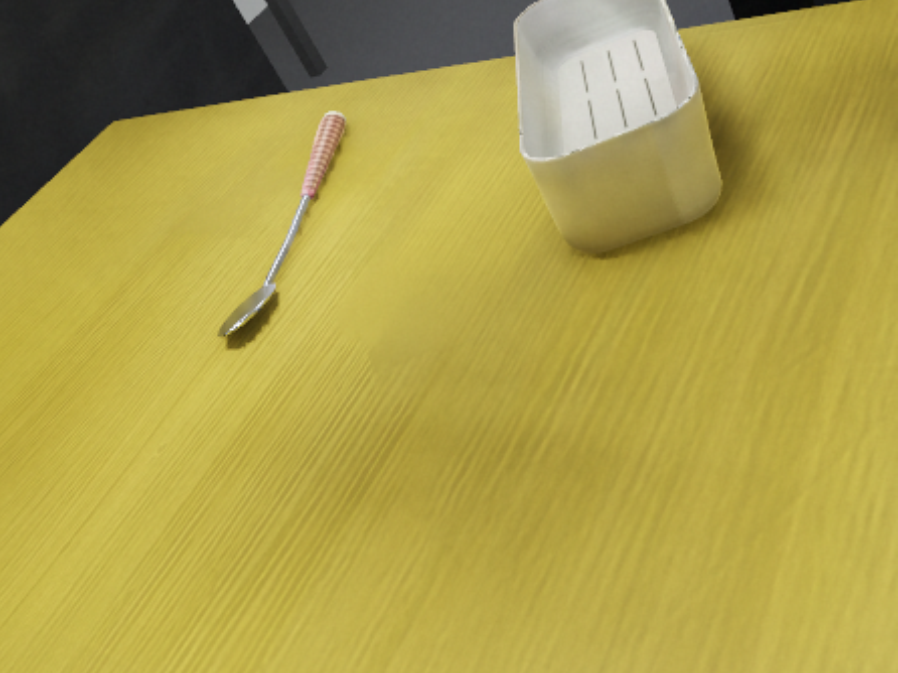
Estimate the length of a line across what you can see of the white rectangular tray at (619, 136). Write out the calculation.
Real size ~ 7.1 cm
Edges: (519, 145), (696, 76)
Size in pixels = sqrt((696 - 519)**2 + (145 - 76)**2) = 190 px
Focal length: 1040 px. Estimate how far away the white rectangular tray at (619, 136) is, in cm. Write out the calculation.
Depth = focal length * real size / size in pixels = 1040 * 7.1 / 190 = 38.9 cm
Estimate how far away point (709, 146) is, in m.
0.392
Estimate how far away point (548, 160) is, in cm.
38.9
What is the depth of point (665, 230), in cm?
40.4
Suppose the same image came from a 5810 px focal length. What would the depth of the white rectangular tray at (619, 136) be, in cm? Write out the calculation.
Depth = focal length * real size / size in pixels = 5810 * 7.1 / 190 = 217.1 cm
